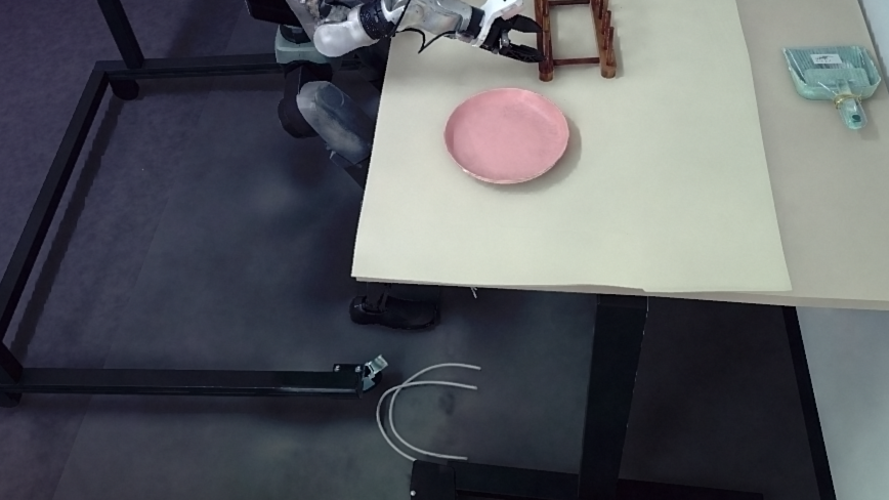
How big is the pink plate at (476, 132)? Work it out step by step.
Real size: about 19.2 cm
Edges: (443, 135), (569, 135)
Size in pixels = 569 - 443 = 126 px
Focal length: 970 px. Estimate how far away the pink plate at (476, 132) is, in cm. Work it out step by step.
Distance from the camera = focal length * real size / size in pixels = 970 * 19.2 / 126 = 147.8 cm
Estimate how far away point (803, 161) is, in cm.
143.2
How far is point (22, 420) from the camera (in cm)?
215.1
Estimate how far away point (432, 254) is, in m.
1.384
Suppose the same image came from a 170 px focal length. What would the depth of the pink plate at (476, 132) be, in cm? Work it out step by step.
Distance from the camera = focal length * real size / size in pixels = 170 * 19.2 / 126 = 25.9 cm
